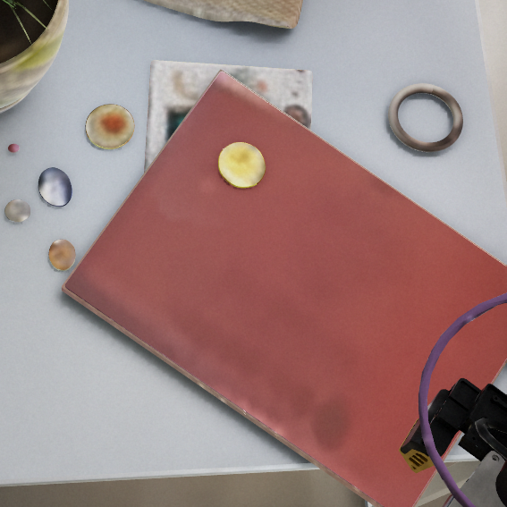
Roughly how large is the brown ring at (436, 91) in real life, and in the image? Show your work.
Actual span ≈ 7.4 cm
Edge pixels: (388, 117), (463, 117)
Apparent span = 463 − 388 = 75 px
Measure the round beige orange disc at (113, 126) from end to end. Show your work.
Actual span ≈ 4.7 cm
Edge pixels: (84, 126), (134, 126)
Apparent span = 134 − 84 = 50 px
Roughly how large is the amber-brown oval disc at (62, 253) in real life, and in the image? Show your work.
Actual span ≈ 3.0 cm
Edge pixels: (62, 238), (62, 270)
Apparent span = 270 − 238 = 32 px
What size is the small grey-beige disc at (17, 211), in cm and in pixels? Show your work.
Actual span ≈ 2.4 cm
Edge pixels: (4, 211), (30, 211)
Apparent span = 30 − 4 = 26 px
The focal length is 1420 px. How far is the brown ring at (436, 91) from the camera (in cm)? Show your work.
Depth = focal length × actual span ÷ apparent span = 1420 × 7.4 ÷ 75 = 140.1 cm
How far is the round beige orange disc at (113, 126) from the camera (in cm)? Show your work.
Depth = focal length × actual span ÷ apparent span = 1420 × 4.7 ÷ 50 = 133.5 cm
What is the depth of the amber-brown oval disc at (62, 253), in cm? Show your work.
Depth = focal length × actual span ÷ apparent span = 1420 × 3.0 ÷ 32 = 133.1 cm
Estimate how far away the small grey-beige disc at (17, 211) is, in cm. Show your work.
Depth = focal length × actual span ÷ apparent span = 1420 × 2.4 ÷ 26 = 131.1 cm
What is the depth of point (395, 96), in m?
1.376
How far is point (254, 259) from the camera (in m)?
1.303
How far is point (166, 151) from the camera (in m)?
1.324
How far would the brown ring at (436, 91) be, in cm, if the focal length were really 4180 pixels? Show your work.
Depth = focal length × actual span ÷ apparent span = 4180 × 7.4 ÷ 75 = 412.4 cm
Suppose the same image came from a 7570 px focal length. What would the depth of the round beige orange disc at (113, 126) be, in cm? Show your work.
Depth = focal length × actual span ÷ apparent span = 7570 × 4.7 ÷ 50 = 711.6 cm
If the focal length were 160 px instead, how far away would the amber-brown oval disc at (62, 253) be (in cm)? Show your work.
Depth = focal length × actual span ÷ apparent span = 160 × 3.0 ÷ 32 = 15.0 cm
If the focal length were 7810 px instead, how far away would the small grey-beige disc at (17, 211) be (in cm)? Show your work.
Depth = focal length × actual span ÷ apparent span = 7810 × 2.4 ÷ 26 = 720.9 cm
